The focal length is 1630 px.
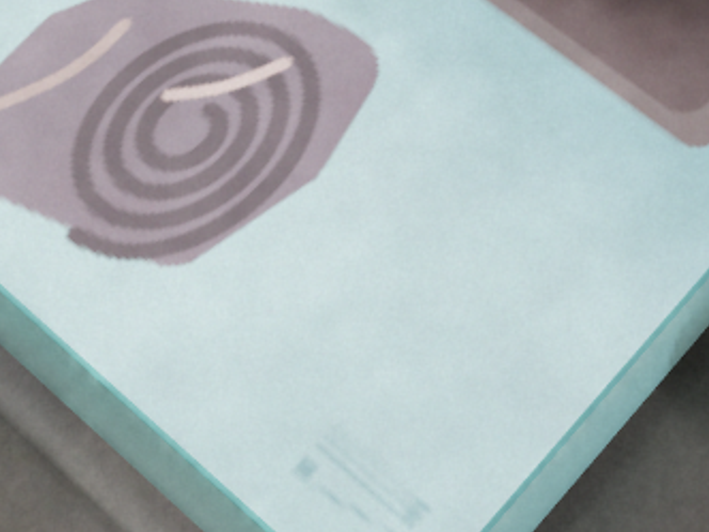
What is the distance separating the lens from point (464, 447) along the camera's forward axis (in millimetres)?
255

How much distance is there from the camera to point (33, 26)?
28.8cm

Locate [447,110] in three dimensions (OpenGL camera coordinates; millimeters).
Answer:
(16, 27, -280)

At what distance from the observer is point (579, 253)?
0.269 meters

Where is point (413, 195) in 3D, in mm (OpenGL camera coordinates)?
(10, 12, -273)

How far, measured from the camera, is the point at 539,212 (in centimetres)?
27.2

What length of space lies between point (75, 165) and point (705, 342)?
127 mm

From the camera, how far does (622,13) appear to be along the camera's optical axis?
11.33 inches

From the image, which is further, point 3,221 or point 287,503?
point 3,221

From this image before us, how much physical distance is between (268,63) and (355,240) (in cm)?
3.8

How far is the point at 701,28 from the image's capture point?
0.939 ft

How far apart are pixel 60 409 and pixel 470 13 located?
108mm

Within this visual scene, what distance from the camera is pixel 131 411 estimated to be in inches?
10.22

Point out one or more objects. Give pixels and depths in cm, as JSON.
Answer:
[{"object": "teal box", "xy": [379, 317], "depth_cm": 26.4}]

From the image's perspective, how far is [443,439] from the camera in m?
0.256

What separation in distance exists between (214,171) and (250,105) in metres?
0.014

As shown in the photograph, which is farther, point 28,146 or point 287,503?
point 28,146
